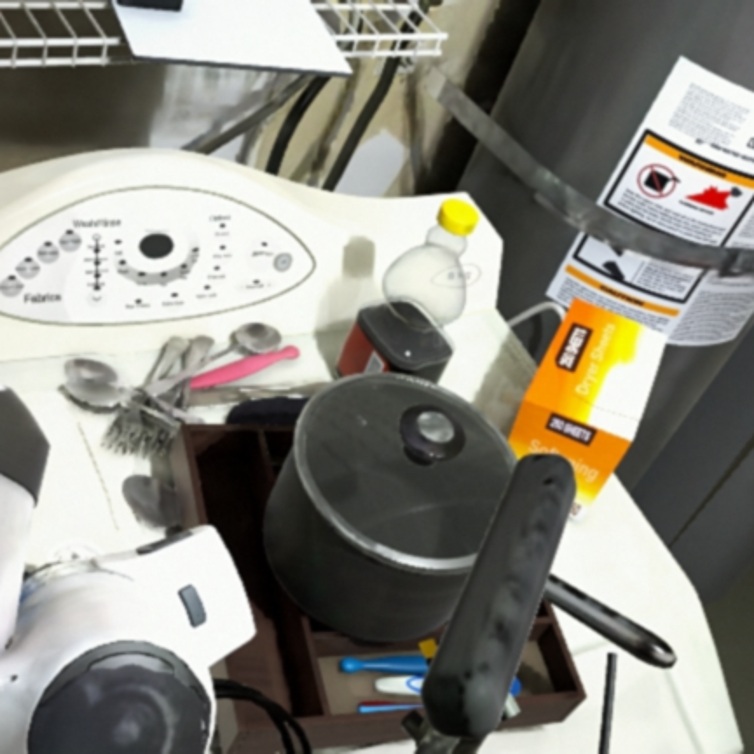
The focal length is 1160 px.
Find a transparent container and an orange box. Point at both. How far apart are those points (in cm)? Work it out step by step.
Transparent container: pixel (421, 335), depth: about 114.0 cm
Orange box: pixel (601, 391), depth: about 114.8 cm
Difference in the image plane: about 18.6 cm
Depth difference = 114.8 - 114.0 = 0.8 cm
Distance = sqrt(difference in the image plane^2 + depth difference^2) = sqrt(18.6^2 + 0.8^2) = 18.6 cm
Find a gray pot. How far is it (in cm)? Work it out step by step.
Location: (402, 601)
Opposite edges: (265, 507), (441, 626)
Span in the image = sqrt((441 - 265)^2 + (626 - 507)^2) = 212 px
Actual span: about 17.2 cm
Distance = focal length * actual span / span in the image = 1160 * 17.2 / 212 = 94.1 cm
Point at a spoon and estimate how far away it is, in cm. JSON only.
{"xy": [252, 332], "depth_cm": 122.0}
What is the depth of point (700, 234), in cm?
141.1
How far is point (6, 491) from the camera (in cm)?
46.3
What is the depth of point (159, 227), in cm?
113.6
